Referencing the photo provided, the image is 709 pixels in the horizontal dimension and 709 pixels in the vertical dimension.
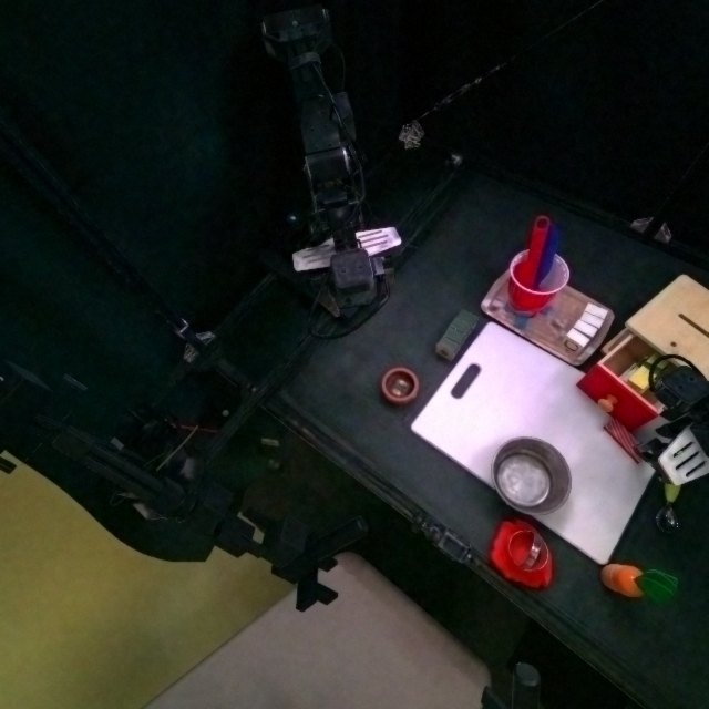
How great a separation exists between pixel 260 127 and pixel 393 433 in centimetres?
62.2

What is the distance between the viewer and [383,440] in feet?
2.550

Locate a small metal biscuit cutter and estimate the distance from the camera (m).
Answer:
(528, 564), 0.602 m

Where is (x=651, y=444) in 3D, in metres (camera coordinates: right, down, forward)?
(0.429, 0.130, 0.617)

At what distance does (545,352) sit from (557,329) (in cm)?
6.1

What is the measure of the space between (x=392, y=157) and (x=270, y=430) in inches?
36.47

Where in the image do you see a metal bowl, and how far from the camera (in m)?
(534, 476), 0.716 m

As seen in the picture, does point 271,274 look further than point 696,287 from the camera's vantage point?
Yes

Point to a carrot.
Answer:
(649, 581)

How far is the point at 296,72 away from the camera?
58.1cm

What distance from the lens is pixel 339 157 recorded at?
498mm

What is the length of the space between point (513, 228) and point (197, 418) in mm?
842

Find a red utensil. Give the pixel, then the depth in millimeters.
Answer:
[530,268], 789 millimeters

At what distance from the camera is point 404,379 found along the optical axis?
812 millimetres

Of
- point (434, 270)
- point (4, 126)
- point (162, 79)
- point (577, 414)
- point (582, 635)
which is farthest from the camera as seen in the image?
point (434, 270)

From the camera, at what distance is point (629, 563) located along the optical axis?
0.657 metres

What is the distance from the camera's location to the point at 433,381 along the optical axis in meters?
0.817

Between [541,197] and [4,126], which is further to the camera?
[541,197]

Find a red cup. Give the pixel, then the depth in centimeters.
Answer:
(526,300), 78.4 centimeters

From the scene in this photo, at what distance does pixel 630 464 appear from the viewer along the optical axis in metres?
0.711

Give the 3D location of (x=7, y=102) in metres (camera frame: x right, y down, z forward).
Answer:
(-0.363, -0.263, 0.447)

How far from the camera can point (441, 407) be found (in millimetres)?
786
